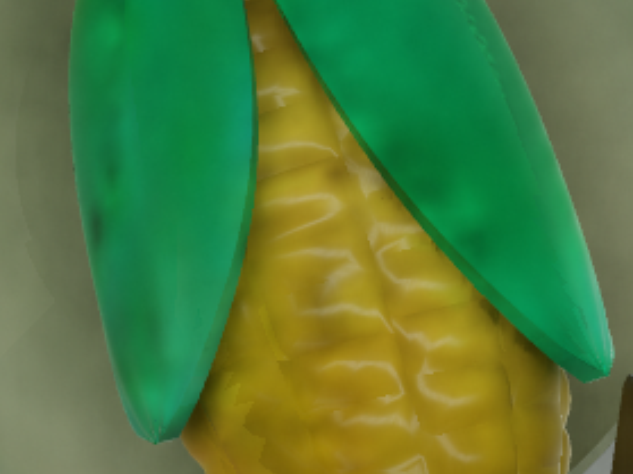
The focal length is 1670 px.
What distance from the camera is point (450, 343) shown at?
13.1cm

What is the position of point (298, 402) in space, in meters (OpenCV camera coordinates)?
(-0.001, 0.013, 0.132)

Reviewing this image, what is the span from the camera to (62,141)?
0.180 meters

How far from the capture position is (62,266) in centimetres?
17.9

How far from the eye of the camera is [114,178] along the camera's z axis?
0.139 meters

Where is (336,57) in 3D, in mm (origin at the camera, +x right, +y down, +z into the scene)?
(2, -14, 133)

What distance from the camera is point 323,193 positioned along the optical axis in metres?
0.132

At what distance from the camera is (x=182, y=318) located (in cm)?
13.3

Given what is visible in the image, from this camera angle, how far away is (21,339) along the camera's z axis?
0.169 meters

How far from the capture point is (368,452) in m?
0.131

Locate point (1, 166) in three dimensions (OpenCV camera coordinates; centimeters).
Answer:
(-3.3, -0.7, 17.4)

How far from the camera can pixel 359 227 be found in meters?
0.132

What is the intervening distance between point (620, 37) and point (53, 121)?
60 millimetres
